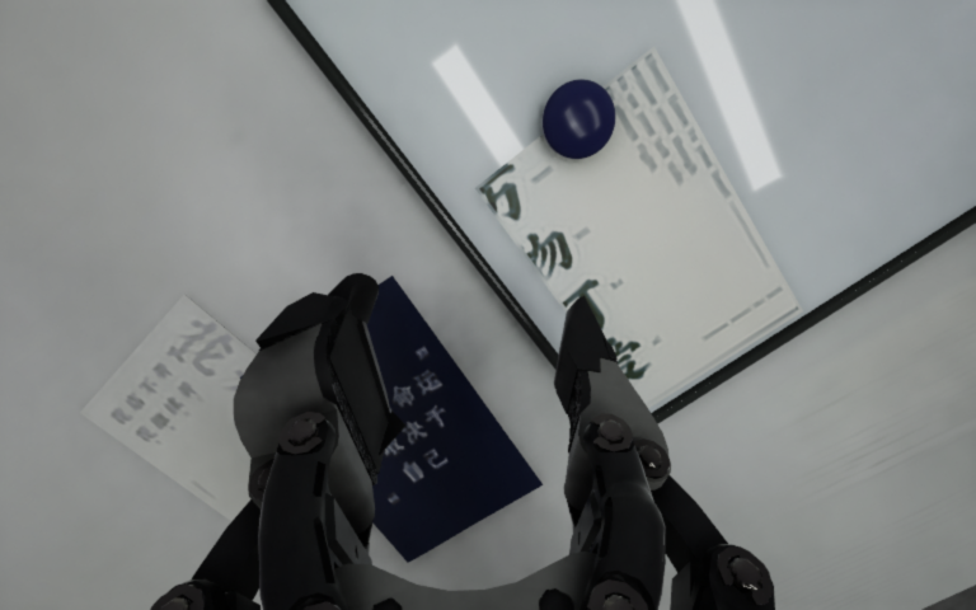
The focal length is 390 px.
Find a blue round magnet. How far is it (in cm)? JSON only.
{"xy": [564, 123], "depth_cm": 15.9}
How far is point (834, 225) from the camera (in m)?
0.18
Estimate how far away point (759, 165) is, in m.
0.18
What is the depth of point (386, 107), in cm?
16.8
